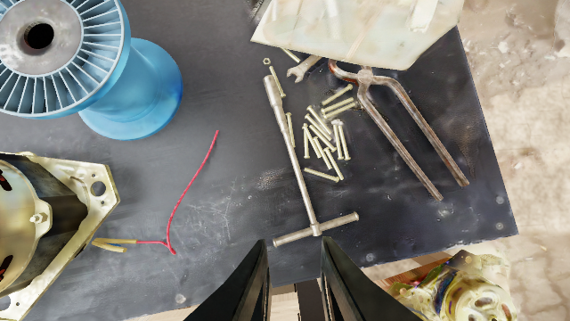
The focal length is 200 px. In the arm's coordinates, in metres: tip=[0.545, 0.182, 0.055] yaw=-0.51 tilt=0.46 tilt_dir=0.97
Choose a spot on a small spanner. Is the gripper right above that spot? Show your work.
Small spanner: at (299, 70)
Going straight down, the gripper lands at: (285, 207)
Error right in the image: about 0.026 m
Error up in the image: about 0.163 m
Image right, in the arm's axes = (cos(yaw), sin(yaw)) = (cos(-0.51), sin(-0.51)) = (0.873, -0.488)
Image up, in the arm's axes = (-sin(yaw), cos(yaw)) = (0.488, 0.873)
Move = error right * image right + error up * image up = 0.026 * (0.873, -0.488) + 0.163 * (0.488, 0.873) = (0.102, 0.130) m
Target = tip + move = (0.545, 0.182) + (0.102, 0.130) = (0.647, 0.312) m
Length of the move = sqrt(0.102^2 + 0.130^2) = 0.165 m
Lined up (within 0.02 m)? 0.165 >= 0.02, so no
